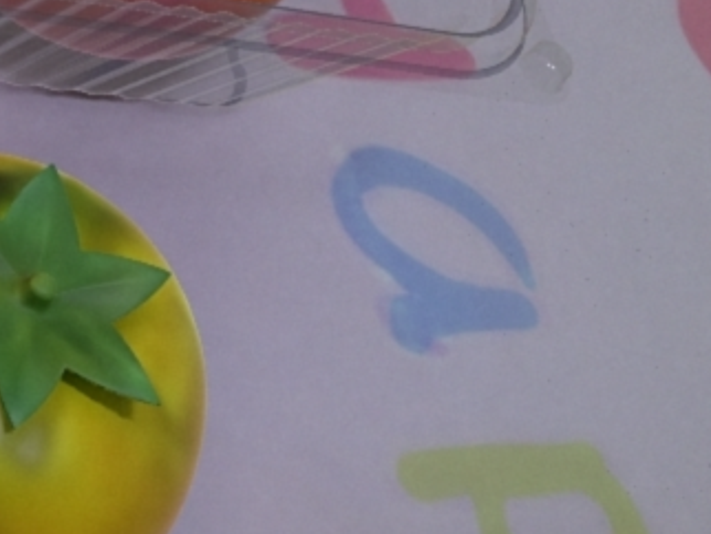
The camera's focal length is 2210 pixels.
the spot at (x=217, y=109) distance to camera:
41.4 centimetres.
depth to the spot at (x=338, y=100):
43.5 centimetres.
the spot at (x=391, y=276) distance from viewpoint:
41.5 centimetres.
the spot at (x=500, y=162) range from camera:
45.3 centimetres.
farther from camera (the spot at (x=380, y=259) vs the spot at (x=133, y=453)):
The spot at (x=380, y=259).
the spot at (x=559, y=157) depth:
46.4 centimetres.
